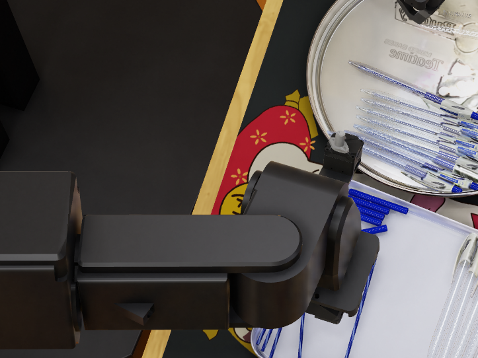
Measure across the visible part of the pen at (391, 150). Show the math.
Physical span ≈ 12.8 cm
Edge pixels: (344, 129), (470, 185)
Span in pixels = √((470 − 344)² + (185 − 129)²) = 138 px
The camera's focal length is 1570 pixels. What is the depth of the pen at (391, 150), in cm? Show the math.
Depth = focal length × physical span / span in pixels = 1570 × 12.8 / 138 = 145.6 cm
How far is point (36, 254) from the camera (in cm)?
101.3
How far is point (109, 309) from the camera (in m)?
1.067
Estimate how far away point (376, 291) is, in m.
1.360
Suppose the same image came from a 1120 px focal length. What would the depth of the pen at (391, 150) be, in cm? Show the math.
Depth = focal length × physical span / span in pixels = 1120 × 12.8 / 138 = 103.9 cm
